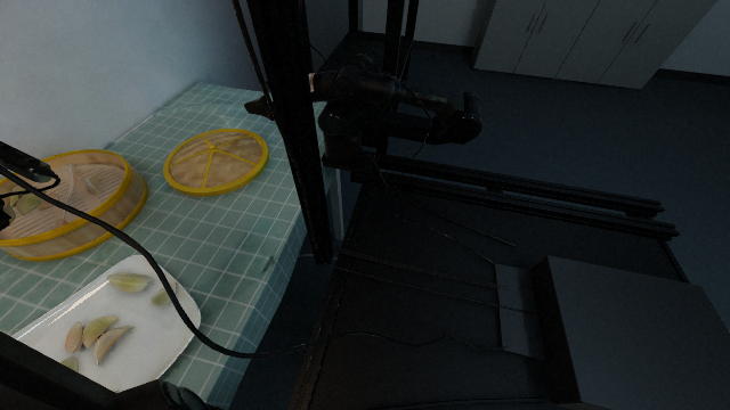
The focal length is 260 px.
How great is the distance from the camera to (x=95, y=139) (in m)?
0.700

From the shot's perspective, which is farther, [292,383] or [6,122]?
[292,383]

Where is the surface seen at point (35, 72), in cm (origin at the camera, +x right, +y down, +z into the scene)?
(-71.9, -29.0, 56.9)

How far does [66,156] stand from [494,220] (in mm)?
1022

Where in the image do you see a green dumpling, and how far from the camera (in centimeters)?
[90,336], 41.4 centimeters

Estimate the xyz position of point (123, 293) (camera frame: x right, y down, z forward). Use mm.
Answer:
(-436, 160, 471)

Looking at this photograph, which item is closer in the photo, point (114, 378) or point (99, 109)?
point (114, 378)

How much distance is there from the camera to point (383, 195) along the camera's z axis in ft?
2.190

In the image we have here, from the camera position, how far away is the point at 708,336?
0.407m

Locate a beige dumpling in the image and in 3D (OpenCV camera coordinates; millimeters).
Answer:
(116, 334), at (-394, 205, 413)

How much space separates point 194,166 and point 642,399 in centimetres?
92.7

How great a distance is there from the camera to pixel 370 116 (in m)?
0.576

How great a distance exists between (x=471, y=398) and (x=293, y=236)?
44.1 cm

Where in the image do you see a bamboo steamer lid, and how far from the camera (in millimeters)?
(237, 154), 682 millimeters

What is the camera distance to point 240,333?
0.440 meters

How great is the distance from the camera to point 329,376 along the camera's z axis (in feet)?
1.375

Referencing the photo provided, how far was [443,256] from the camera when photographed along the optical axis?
56.0 centimetres

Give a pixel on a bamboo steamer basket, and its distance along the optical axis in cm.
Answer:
(116,206), 54.1 cm

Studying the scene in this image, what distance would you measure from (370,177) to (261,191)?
272mm

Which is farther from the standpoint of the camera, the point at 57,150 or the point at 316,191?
the point at 57,150

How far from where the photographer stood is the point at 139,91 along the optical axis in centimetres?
78.7
